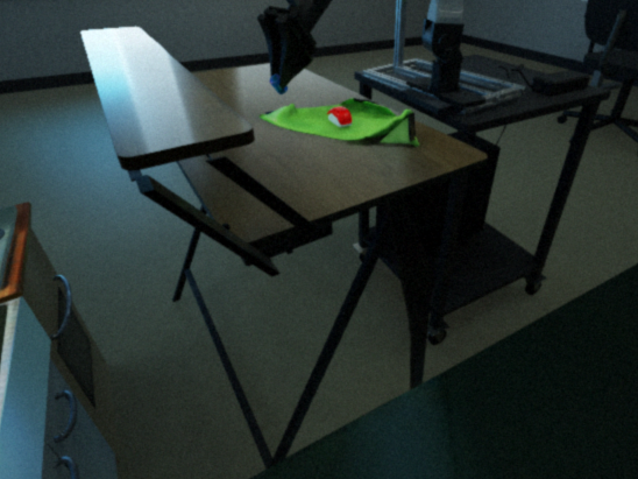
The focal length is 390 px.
The distance of the surface at <222, 129> from the surface at <453, 175> is about 350 mm.
The distance of the green cloth at <317, 120> from the surface at <298, 28> is about 167 mm.
The distance of the surface at <210, 101> from the surface at <475, 209> is about 1048 mm.
The distance of the surface at <355, 182> from the surface at <442, 62> is about 422 mm.
Seen from the camera, the surface at <355, 182> lies at a depth of 556 mm.
Ranking the green cloth at <317, 120> and the surface at <210, 101> by depth, the farther comes out as the green cloth at <317, 120>.
Between the surface at <442, 62> and the surface at <453, 175>, the one more in the foreground is the surface at <453, 175>.
Between the surface at <298, 28> and the surface at <222, 129>, the one lying at greater depth is the surface at <298, 28>.
